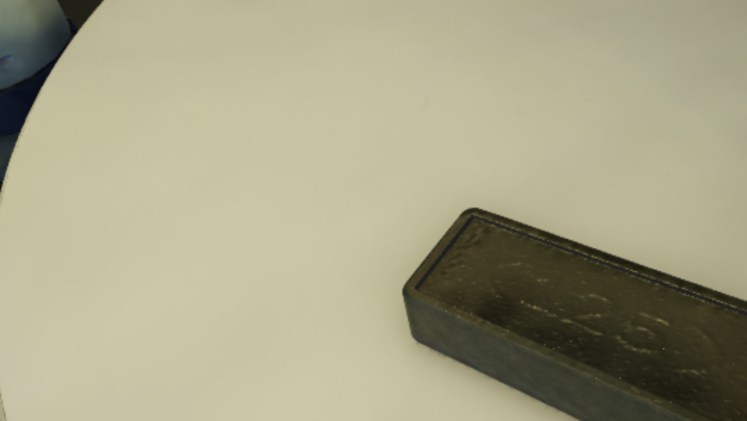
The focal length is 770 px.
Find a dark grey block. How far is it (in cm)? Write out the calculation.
Position in the image: (550, 345)
Edges: (574, 418), (636, 262)
Span in the image = √((636 − 574)² + (418 − 262)²) = 168 px
Real span ≈ 5.7 cm
Distance = focal length × real span / span in the image = 770 × 5.7 / 168 = 26.1 cm
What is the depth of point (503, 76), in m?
0.400
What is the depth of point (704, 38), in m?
0.389
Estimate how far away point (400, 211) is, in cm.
34.6
